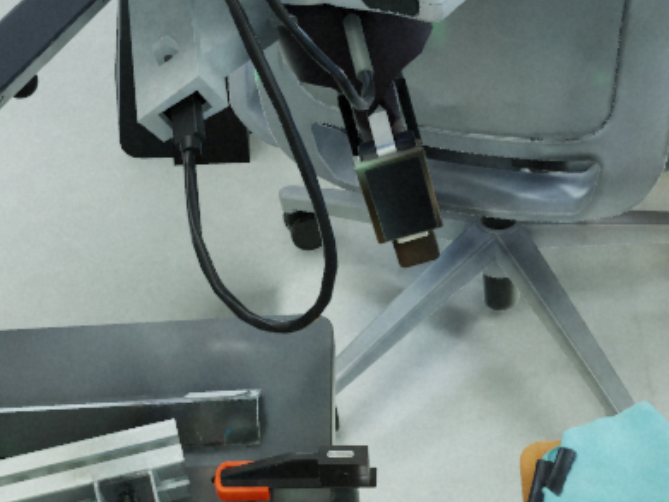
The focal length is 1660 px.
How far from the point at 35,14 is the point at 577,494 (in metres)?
0.553

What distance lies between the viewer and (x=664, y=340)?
219.4 cm

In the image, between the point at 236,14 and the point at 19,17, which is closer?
the point at 236,14

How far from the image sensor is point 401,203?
0.798m

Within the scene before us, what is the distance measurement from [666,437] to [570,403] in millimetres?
814

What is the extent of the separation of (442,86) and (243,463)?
677 mm

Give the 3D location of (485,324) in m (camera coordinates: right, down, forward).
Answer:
(0.203, 0.099, 2.243)

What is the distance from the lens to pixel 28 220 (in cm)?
248.3

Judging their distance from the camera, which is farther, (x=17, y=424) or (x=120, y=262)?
(x=120, y=262)

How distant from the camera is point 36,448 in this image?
116.6 cm

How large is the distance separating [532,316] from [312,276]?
1.041ft

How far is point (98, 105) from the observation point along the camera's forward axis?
2.677 m

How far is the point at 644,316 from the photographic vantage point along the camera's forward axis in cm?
223.0

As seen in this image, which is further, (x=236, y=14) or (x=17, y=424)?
(x=17, y=424)

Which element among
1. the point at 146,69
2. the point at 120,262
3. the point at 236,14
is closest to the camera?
the point at 236,14

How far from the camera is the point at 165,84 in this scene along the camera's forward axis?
737 millimetres

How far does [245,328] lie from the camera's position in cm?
124.5

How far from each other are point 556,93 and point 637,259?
0.682 metres

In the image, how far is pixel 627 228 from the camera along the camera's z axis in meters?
2.157

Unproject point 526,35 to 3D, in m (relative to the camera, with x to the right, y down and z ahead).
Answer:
(0.187, -0.210, 1.633)

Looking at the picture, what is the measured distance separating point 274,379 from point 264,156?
136.4cm

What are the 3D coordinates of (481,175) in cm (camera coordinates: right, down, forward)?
(16.3, -8.3, 184.6)

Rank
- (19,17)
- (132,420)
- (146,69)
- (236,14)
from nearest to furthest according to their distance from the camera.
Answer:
(236,14)
(146,69)
(19,17)
(132,420)
